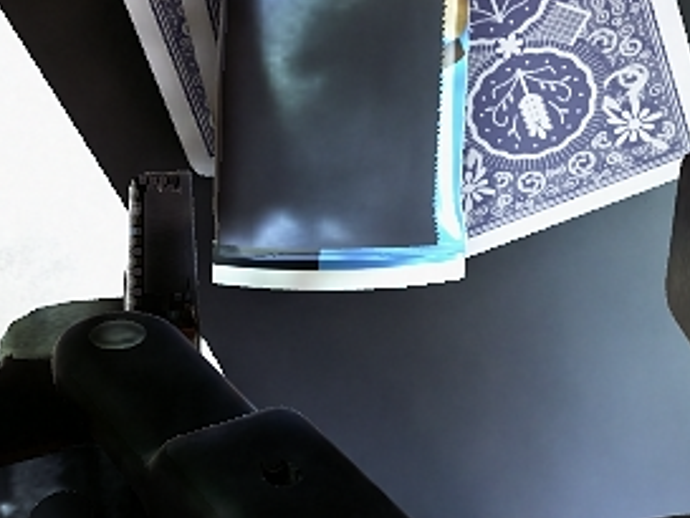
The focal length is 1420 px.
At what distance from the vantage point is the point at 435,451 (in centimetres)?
35.2

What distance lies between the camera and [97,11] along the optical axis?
0.270 meters

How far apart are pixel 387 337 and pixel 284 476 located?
0.229 m

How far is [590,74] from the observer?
277mm

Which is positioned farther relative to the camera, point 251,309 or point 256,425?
point 251,309

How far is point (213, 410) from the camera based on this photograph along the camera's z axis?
0.113 metres

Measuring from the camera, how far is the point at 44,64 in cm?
27.5

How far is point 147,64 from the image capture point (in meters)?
0.278

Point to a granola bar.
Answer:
(350,160)

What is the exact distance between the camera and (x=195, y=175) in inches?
11.61

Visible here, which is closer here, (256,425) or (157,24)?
(256,425)

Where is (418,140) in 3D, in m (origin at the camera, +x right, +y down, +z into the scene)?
(0.014, -0.022, 0.267)

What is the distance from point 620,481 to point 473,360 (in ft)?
0.196

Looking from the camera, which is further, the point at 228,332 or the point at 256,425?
the point at 228,332

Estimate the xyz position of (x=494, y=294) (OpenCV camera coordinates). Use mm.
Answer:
(34, 8, 324)

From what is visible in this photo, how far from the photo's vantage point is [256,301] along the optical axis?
0.317m

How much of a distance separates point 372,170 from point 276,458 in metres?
0.172
